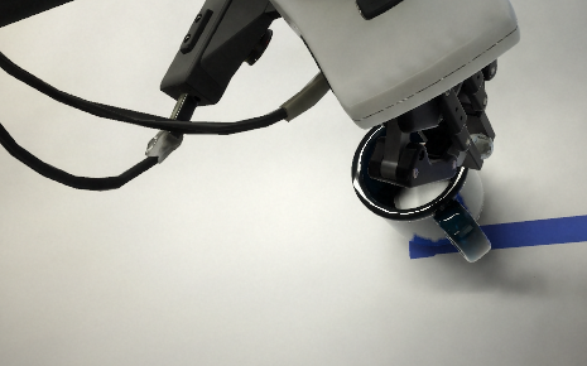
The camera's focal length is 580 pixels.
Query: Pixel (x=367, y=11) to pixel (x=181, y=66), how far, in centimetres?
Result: 12.4 centimeters.
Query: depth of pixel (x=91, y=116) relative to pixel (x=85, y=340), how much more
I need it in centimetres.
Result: 16.4 centimeters.
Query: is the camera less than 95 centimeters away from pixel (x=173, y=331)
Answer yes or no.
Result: Yes.
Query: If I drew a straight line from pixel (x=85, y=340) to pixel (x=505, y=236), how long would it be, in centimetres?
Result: 50.5 centimeters.
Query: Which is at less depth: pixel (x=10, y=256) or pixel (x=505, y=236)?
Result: Pixel (x=505, y=236).
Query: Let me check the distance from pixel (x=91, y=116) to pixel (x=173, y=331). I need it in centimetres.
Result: 38.5 centimeters.
